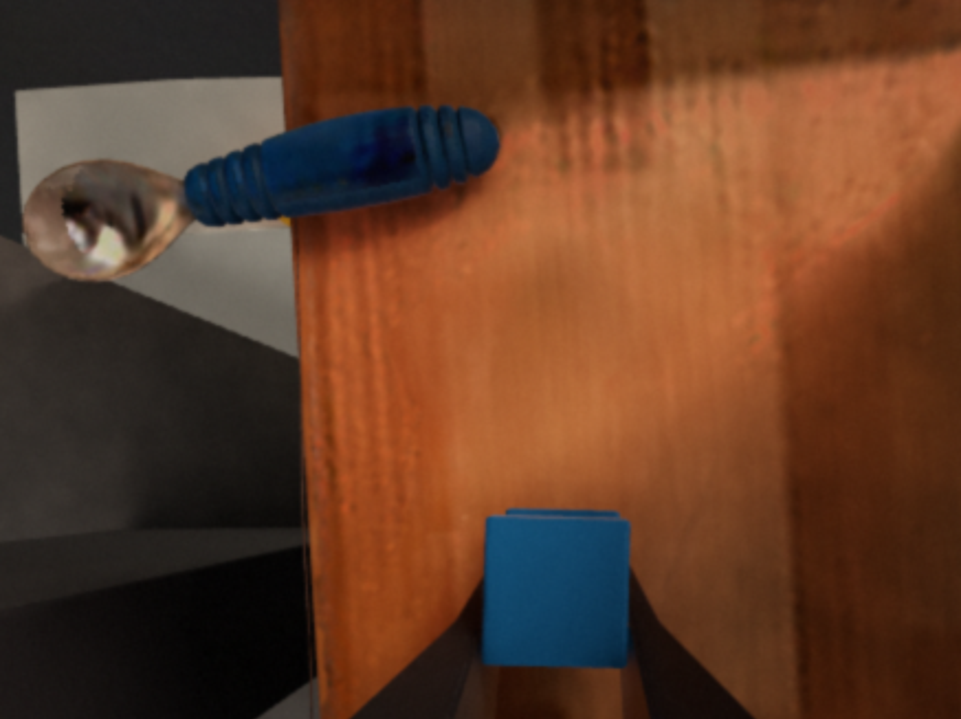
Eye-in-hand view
> need to line up on the spoon located at x=82, y=209, how much each way
Options: left 13.6 cm, then up 8.7 cm | right 13.6 cm, then up 8.7 cm | left 13.6 cm, then down 8.7 cm | right 13.6 cm, then down 8.7 cm
left 13.6 cm, then up 8.7 cm
> Determine if the end effector, advanced 9 cm along its pointing direction, would still be short of the spoon located at x=82, y=209.
Options: No | Yes
No
